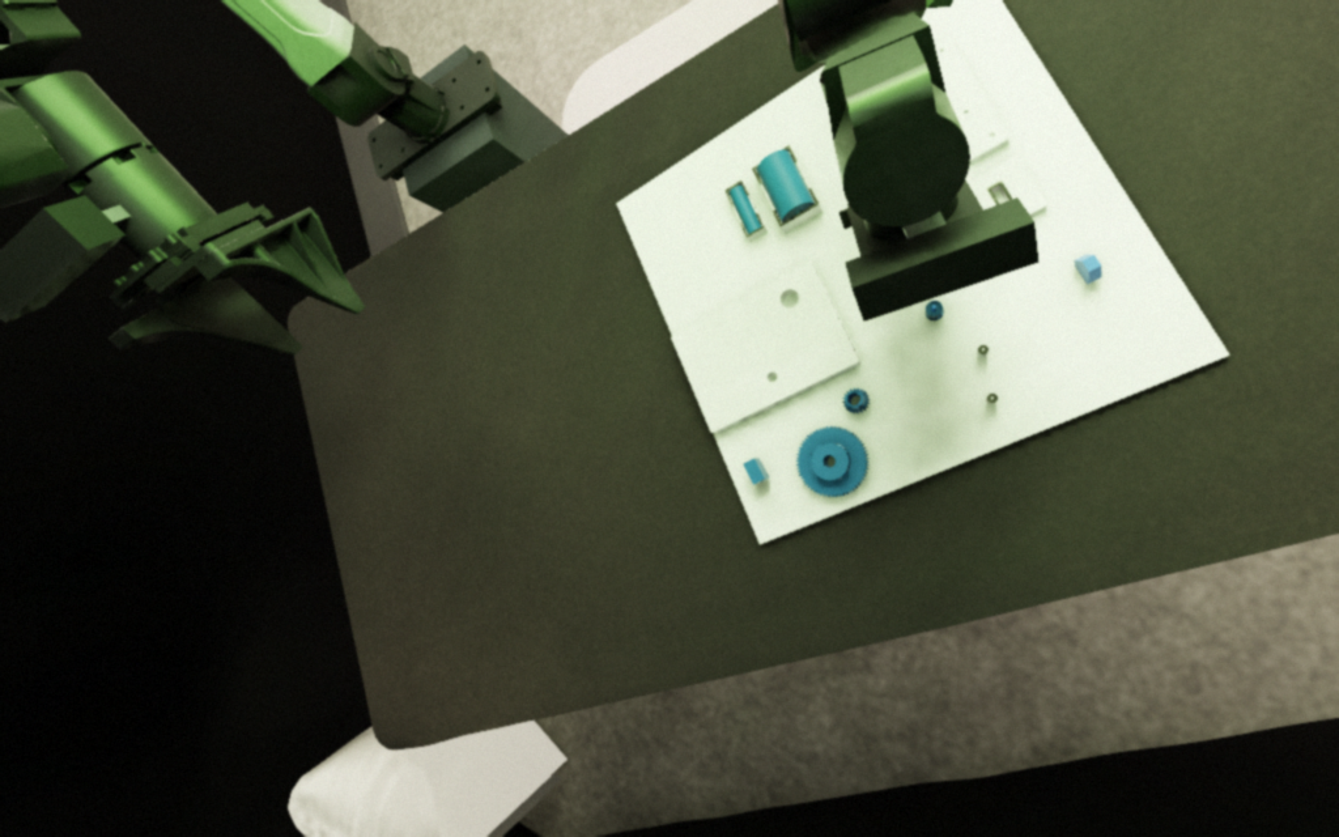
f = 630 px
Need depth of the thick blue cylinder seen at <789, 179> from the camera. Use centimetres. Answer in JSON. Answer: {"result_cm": 56.6}
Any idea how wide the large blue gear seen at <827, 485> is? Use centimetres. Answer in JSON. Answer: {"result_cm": 6.1}
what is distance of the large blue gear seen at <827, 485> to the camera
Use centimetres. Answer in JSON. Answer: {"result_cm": 55.6}
